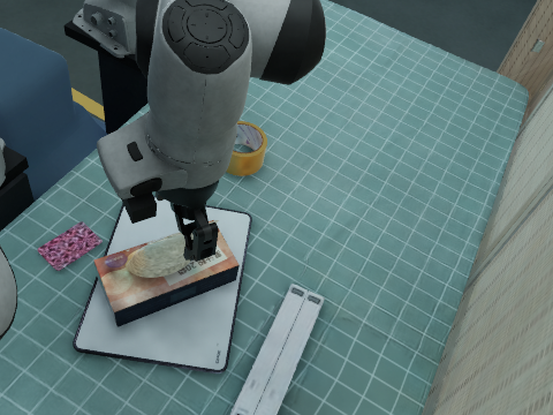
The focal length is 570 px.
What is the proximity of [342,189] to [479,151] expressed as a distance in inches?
14.06

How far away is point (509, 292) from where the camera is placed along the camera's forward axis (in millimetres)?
789

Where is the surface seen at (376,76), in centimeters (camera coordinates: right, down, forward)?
(23.7, -31.1, 134.0)

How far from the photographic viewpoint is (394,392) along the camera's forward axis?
859mm

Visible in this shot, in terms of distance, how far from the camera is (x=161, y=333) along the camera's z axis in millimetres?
852

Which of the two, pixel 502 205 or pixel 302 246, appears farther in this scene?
pixel 502 205

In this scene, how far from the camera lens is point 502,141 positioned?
1.269 m

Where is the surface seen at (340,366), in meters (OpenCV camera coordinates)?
(0.099, 0.245, 0.872)

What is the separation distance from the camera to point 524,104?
136.9cm

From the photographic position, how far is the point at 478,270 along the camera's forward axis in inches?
40.86

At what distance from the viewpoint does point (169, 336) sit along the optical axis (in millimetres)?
852

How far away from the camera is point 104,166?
0.547 meters

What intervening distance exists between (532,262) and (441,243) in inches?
11.99

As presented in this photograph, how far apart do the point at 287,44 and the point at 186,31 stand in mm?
123

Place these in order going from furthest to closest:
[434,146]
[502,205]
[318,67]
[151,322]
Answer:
[318,67]
[434,146]
[502,205]
[151,322]

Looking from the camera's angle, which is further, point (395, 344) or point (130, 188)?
point (395, 344)

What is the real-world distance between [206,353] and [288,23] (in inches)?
20.22
